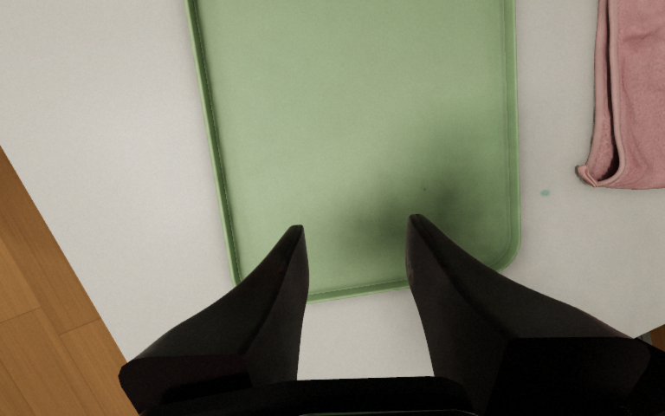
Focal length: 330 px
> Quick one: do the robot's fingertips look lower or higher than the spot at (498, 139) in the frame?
lower
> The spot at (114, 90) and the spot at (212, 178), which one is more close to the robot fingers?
spot at (212, 178)
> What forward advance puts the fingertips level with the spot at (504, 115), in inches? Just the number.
8
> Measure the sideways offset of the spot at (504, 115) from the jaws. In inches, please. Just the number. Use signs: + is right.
6
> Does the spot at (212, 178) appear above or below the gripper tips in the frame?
above
